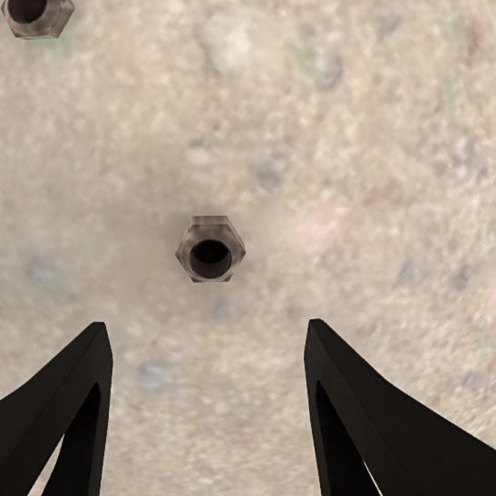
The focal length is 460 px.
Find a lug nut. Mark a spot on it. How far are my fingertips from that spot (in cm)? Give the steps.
Where the fingertips would meet: at (207, 340), depth ~ 10.8 cm
Lug nut: at (199, 248), depth ~ 14.8 cm
Forward = object depth - fingertip depth = 14.8 - 10.8 = 4.0 cm
Right of the fingertips ~ -0.3 cm
Down from the fingertips ~ -1.8 cm
Total distance = sqrt(forward**2 + right**2 + down**2) = sqrt(4.0**2 + (-0.3)**2 + (-1.8)**2) = 4.4 cm
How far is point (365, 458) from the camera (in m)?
0.06
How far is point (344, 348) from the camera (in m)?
0.09
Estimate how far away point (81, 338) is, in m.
0.09
